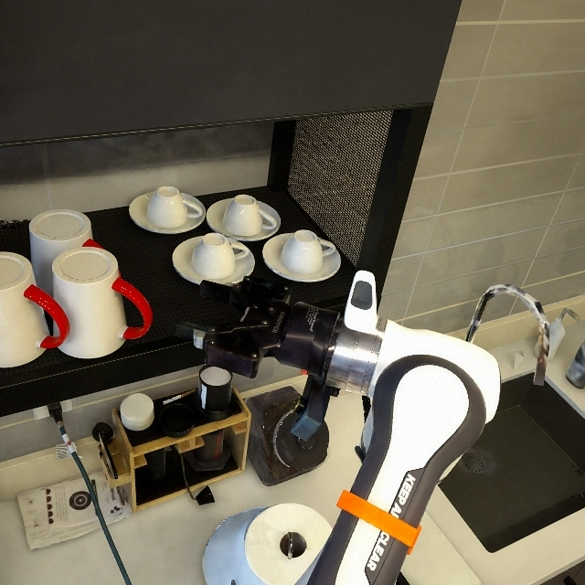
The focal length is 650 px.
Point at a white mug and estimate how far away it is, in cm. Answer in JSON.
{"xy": [98, 329], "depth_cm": 76.7}
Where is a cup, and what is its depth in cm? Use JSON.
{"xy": [212, 247], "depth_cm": 90.8}
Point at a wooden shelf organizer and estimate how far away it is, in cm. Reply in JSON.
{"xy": [142, 497], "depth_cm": 137.0}
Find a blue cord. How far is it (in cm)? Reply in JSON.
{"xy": [67, 450], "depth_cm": 123.2}
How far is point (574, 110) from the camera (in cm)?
144.2
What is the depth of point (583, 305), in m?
2.01
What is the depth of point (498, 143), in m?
1.39
